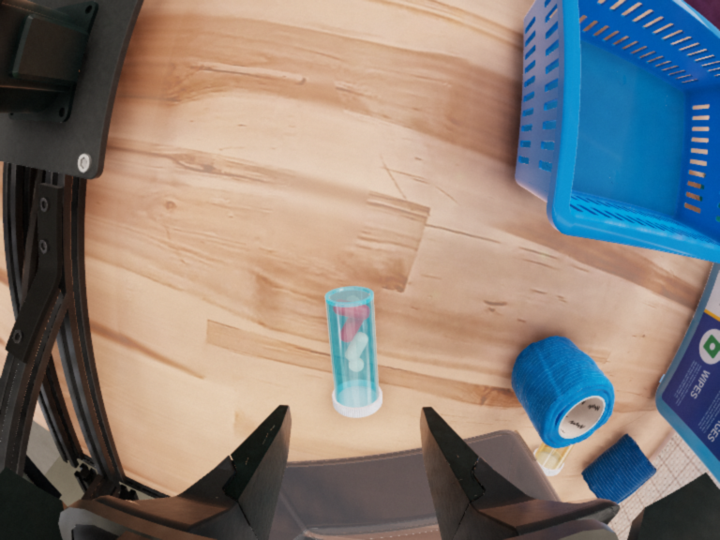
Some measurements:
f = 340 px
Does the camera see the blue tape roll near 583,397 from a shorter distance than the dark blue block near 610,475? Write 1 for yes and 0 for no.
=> 1
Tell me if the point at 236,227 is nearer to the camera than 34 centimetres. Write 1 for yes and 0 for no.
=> 1
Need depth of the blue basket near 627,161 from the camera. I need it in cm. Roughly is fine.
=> About 14 centimetres.
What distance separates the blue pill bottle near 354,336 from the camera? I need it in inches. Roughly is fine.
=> About 6 inches.
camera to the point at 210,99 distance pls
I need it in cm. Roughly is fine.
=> About 14 centimetres.
